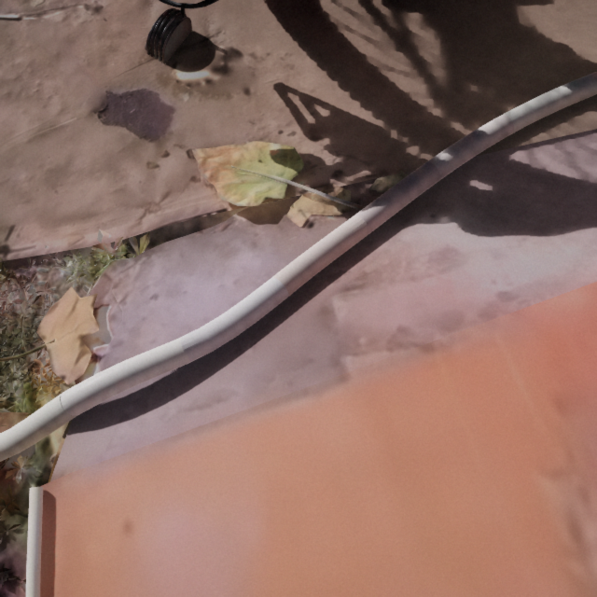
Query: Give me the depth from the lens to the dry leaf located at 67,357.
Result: 71.6 cm from the camera.
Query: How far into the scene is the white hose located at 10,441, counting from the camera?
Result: 66.0 cm or so.
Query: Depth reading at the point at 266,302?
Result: Estimated at 68.2 cm.
